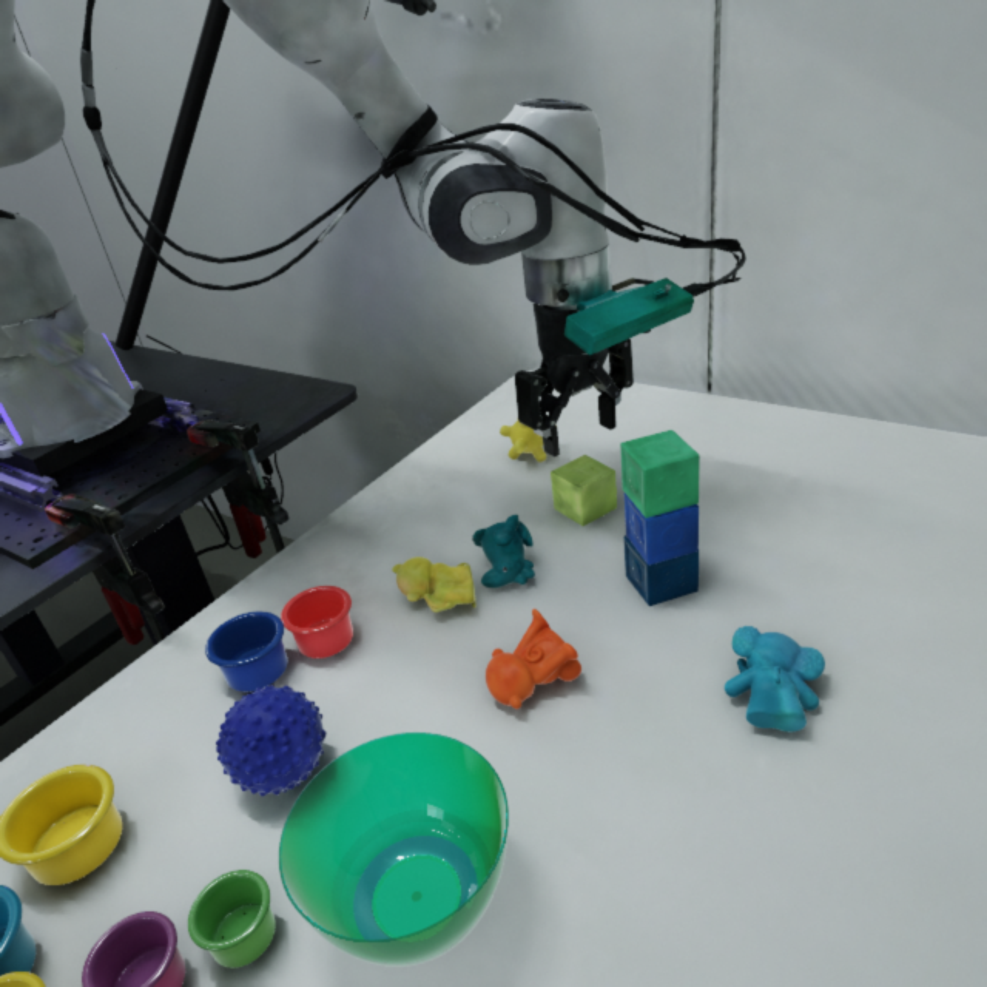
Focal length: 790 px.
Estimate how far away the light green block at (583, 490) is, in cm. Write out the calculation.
True size ≈ 8.4 cm
Edges: (553, 505), (615, 475)
Apparent size = √((615 - 553)² + (505 - 475)²) = 69 px
Distance from the camera = focal length · true size / apparent size = 790 · 8.4 / 69 = 96.2 cm
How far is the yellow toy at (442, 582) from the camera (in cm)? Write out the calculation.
True size ≈ 8.0 cm
Edges: (398, 587), (473, 579)
Apparent size = √((473 - 398)² + (587 - 579)²) = 75 px
Distance from the camera = focal length · true size / apparent size = 790 · 8.0 / 75 = 84.3 cm
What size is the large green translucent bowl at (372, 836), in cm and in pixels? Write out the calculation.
True size ≈ 15.4 cm
Edges: (342, 951), (449, 737)
Apparent size = √((449 - 342)² + (951 - 737)²) = 239 px
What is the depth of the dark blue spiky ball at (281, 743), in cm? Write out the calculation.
True size ≈ 8.3 cm
Edges: (220, 725), (320, 755)
Apparent size = √((320 - 220)² + (755 - 725)²) = 104 px
Distance from the camera = focal length · true size / apparent size = 790 · 8.3 / 104 = 63.0 cm
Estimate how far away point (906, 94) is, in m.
0.836
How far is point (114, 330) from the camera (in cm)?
204.8
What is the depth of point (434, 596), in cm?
80.4
